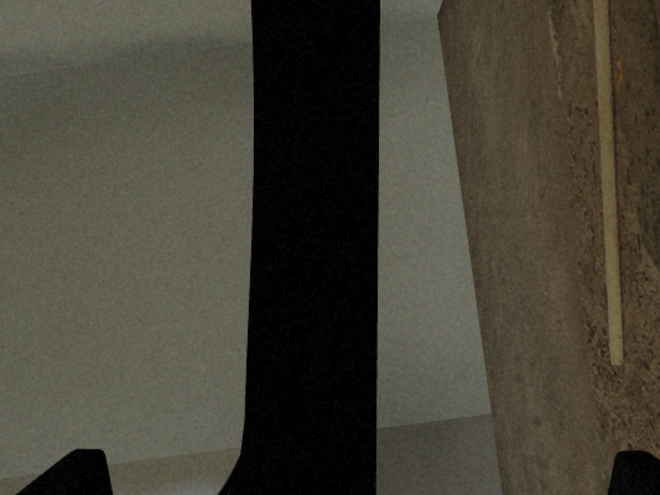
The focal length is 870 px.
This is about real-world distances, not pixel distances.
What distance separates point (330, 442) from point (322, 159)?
0.126 feet

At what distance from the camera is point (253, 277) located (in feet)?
0.382

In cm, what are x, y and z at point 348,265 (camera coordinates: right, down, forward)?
(0.2, 0.2, 11.5)

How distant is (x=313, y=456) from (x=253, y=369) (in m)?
0.015

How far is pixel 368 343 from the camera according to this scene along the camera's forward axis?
11.7 centimetres

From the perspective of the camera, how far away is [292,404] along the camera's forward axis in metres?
0.118

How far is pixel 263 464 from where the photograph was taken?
0.119m

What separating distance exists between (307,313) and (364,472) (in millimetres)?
24

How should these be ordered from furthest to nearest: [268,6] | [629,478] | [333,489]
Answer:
[333,489] > [268,6] > [629,478]

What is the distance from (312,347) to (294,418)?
0.41 inches

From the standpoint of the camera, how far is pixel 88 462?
0.082m

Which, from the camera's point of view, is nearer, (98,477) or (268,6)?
(98,477)

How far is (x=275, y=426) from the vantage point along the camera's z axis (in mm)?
119

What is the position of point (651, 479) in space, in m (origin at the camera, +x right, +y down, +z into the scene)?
(0.029, 0.021, 0.077)

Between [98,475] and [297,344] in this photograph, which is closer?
[98,475]

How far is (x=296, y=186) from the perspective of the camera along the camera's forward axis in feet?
0.375

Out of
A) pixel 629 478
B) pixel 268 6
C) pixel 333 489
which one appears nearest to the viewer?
pixel 629 478

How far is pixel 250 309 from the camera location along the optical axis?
0.117 metres

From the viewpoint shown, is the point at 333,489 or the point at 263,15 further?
the point at 333,489

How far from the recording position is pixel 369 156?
0.370 feet

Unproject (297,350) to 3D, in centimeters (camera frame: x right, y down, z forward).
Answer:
(-0.4, 1.4, 11.7)
